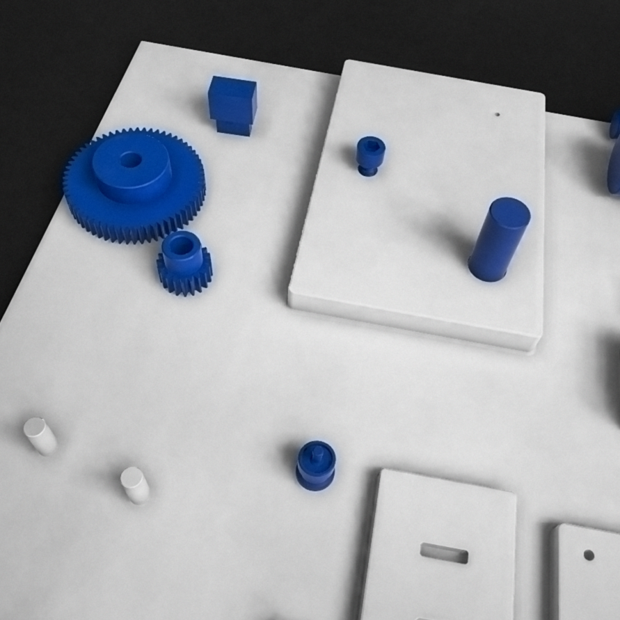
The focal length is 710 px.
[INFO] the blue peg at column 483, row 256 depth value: 28.7 cm
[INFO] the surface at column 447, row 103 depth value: 35.7 cm
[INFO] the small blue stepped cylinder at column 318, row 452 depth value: 24.6 cm
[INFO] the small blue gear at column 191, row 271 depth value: 29.5 cm
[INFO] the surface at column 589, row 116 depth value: 38.6 cm
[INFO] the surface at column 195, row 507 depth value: 25.6 cm
